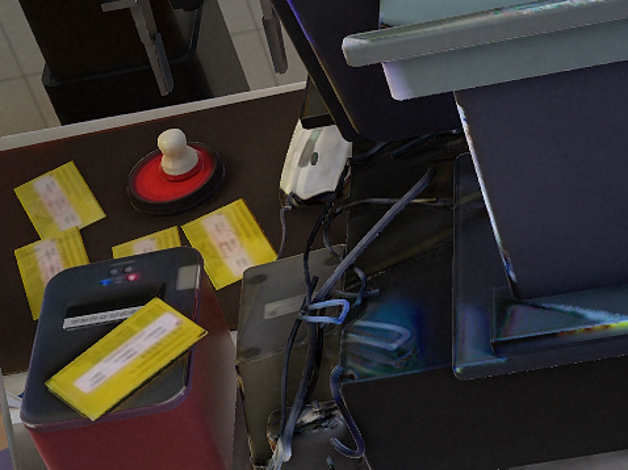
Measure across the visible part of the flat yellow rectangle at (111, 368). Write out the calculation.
True size ≈ 9.8 cm
Opposite edges: (68, 402), (182, 314)
Apparent size = √((182 − 68)² + (402 − 314)²) = 144 px
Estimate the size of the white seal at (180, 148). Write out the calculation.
True size ≈ 4.1 cm
Opposite edges: (180, 130), (182, 181)
Apparent size = √((182 − 180)² + (181 − 130)²) = 51 px
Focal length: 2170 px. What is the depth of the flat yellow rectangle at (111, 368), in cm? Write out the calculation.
Distance = focal length × true size / apparent size = 2170 × 9.8 / 144 = 147.7 cm
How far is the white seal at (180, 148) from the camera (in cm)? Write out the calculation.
Distance = focal length × true size / apparent size = 2170 × 4.1 / 51 = 174.5 cm
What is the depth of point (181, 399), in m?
1.419
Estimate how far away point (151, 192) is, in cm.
173.3
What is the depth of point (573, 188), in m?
1.299
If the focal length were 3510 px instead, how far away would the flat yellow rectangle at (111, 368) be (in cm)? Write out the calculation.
Distance = focal length × true size / apparent size = 3510 × 9.8 / 144 = 238.9 cm
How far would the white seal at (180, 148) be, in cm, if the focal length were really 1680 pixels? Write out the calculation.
Distance = focal length × true size / apparent size = 1680 × 4.1 / 51 = 135.1 cm
